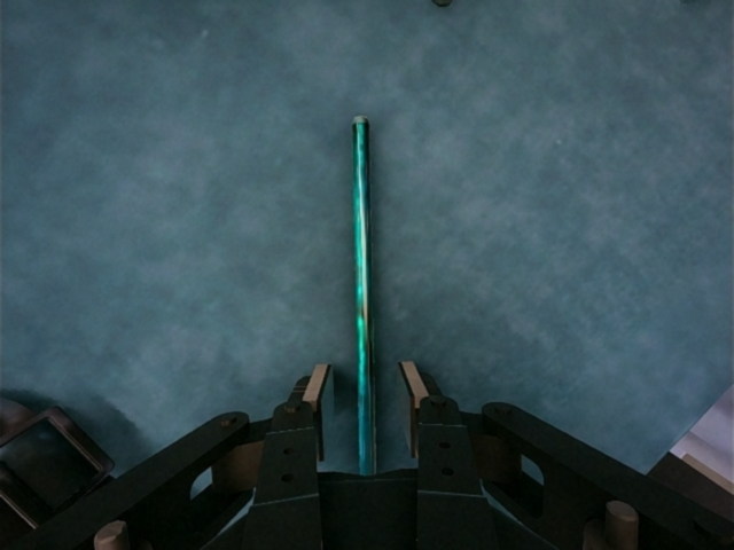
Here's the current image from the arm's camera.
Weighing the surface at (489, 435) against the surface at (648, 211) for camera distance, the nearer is the surface at (489, 435).
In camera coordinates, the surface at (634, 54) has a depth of 14.6 cm.
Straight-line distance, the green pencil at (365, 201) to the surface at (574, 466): 10.8 cm.
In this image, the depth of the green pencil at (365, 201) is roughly 14.1 cm.
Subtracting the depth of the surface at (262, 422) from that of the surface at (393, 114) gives 3.4 cm.
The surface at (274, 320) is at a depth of 15.2 cm.
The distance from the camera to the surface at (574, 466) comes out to 7.7 cm.
